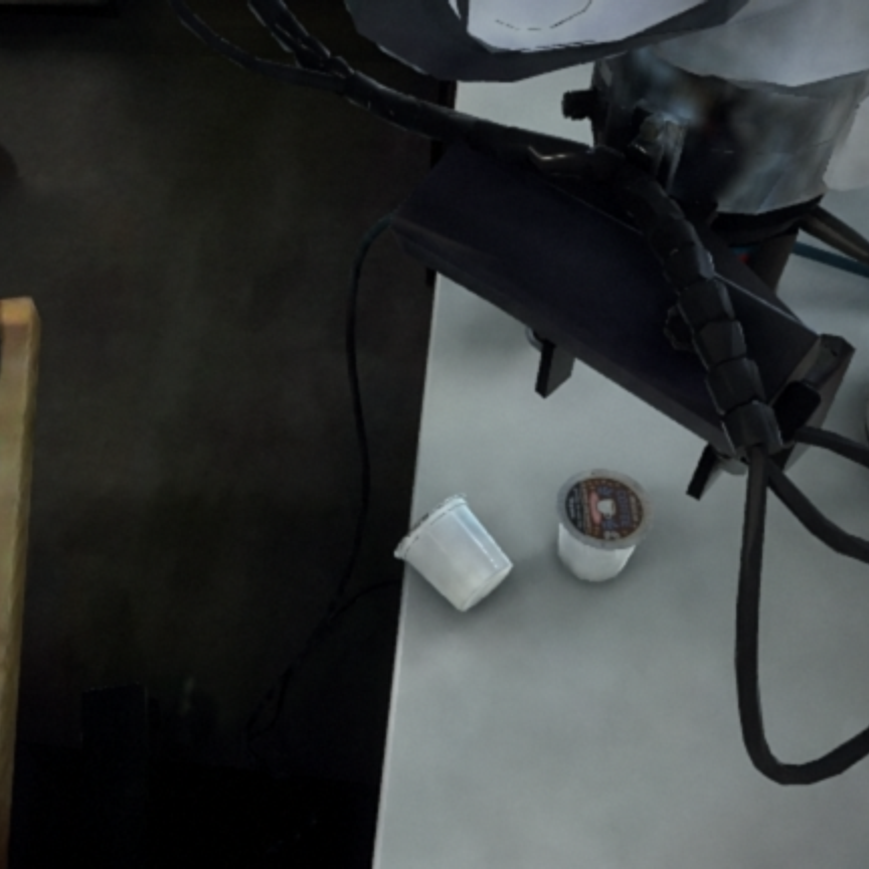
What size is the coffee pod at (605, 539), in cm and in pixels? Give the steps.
Real span ≈ 5.9 cm
Edge pixels: (605, 469), (605, 578)
Span in pixels = 578 - 469 = 109 px
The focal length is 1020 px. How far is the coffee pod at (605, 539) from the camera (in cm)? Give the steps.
Distance from the camera = focal length · real span / span in pixels = 1020 · 5.9 / 109 = 55.2 cm
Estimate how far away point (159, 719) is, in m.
1.39
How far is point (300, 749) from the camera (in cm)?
139.4
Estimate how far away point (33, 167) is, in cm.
219.2
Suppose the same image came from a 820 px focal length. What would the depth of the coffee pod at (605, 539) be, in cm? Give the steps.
Distance from the camera = focal length · real span / span in pixels = 820 · 5.9 / 109 = 44.4 cm
